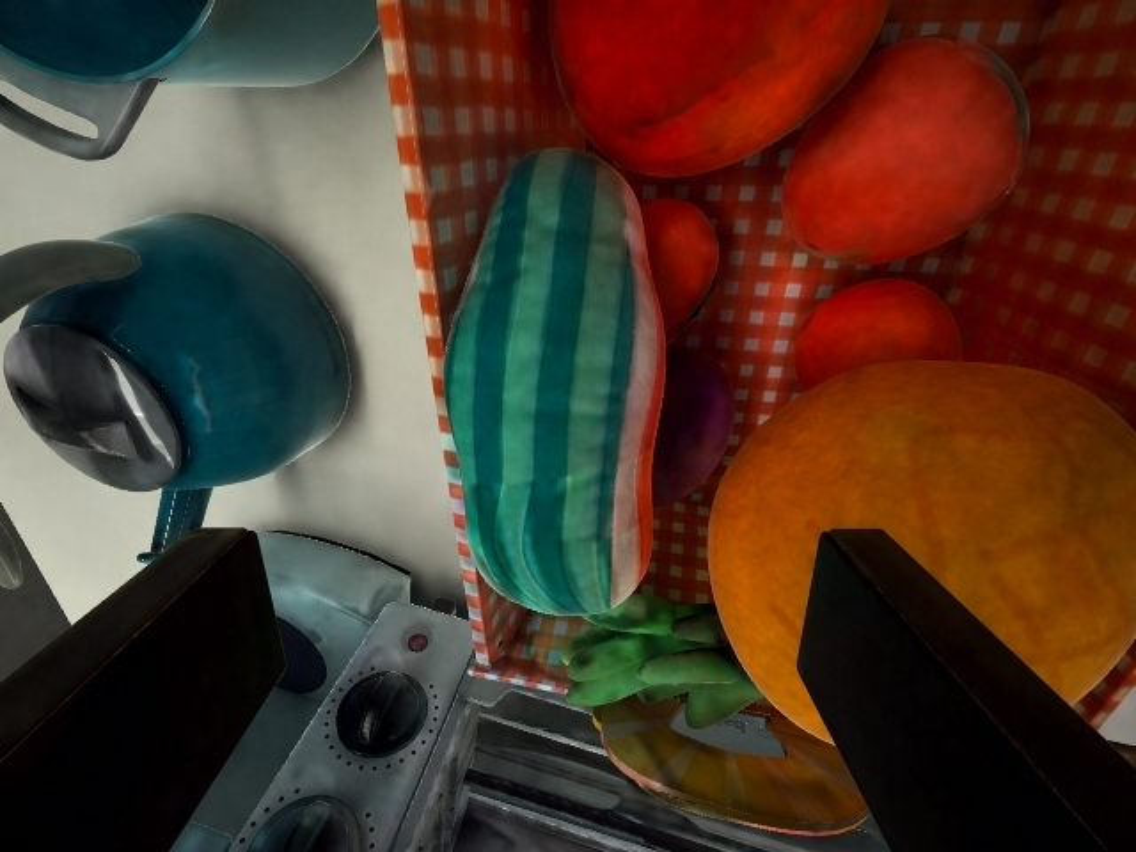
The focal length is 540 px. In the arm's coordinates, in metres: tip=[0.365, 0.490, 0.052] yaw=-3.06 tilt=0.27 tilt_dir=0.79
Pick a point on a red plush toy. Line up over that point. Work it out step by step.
Red plush toy: pixel (897, 151)
Going straight down, the gripper lands at: (599, 404)
Offset right in the image ≈ 0.061 m
Offset up in the image ≈ 0.046 m
Image right, in the arm's axes = (cos(yaw), sin(yaw)) = (cos(-3.06), sin(-3.06)) = (-0.997, -0.082)
Image up, in the arm's axes = (-sin(yaw), cos(yaw)) = (0.082, -0.997)
Move = offset right * image right + offset up * image up = 0.061 * (-0.997, -0.082) + 0.046 * (0.082, -0.997) = (-0.057, -0.051) m
Target = tip + move = (0.365, 0.490) + (-0.057, -0.051) = (0.308, 0.439) m
Length of the move = sqrt((-0.057)^2 + (-0.051)^2) = 0.076 m
Lined up before moving (within 0.02 m)? 0.076 >= 0.02, so no
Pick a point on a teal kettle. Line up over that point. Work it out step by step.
Teal kettle: pixel (270, 387)
Going straight down, the gripper lands at: (599, 404)
Offset right in the image ≈ -0.144 m
Offset up in the image ≈ -0.042 m, ignoring height (the point only appears above the landing spot because of the viewpoint)
Image right, in the arm's axes = (cos(yaw), sin(yaw)) = (cos(-3.06), sin(-3.06)) = (-0.997, -0.082)
Image up, in the arm's axes = (-sin(yaw), cos(yaw)) = (0.082, -0.997)
Move = offset right * image right + offset up * image up = -0.144 * (-0.997, -0.082) + (-0.042) * (0.082, -0.997) = (0.140, 0.054) m
Target = tip + move = (0.365, 0.490) + (0.140, 0.054) = (0.505, 0.544) m
Length of the move = sqrt(0.140^2 + 0.054^2) = 0.150 m
Lined up before moving (within 0.02 m)? 0.150 >= 0.02, so no
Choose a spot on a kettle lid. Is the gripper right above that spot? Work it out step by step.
Kettle lid: pixel (93, 396)
Going straight down, the gripper lands at: (599, 404)
Offset right in the image ≈ -0.183 m
Offset up in the image ≈ -0.032 m
Image right, in the arm's axes = (cos(yaw), sin(yaw)) = (cos(-3.06), sin(-3.06)) = (-0.997, -0.082)
Image up, in the arm's axes = (-sin(yaw), cos(yaw)) = (0.082, -0.997)
Move = offset right * image right + offset up * image up = -0.183 * (-0.997, -0.082) + (-0.032) * (0.082, -0.997) = (0.180, 0.047) m
Target = tip + move = (0.365, 0.490) + (0.180, 0.047) = (0.545, 0.537) m
Length of the move = sqrt(0.180^2 + 0.047^2) = 0.186 m
Lined up (within 0.02 m)? 0.186 >= 0.02, so no
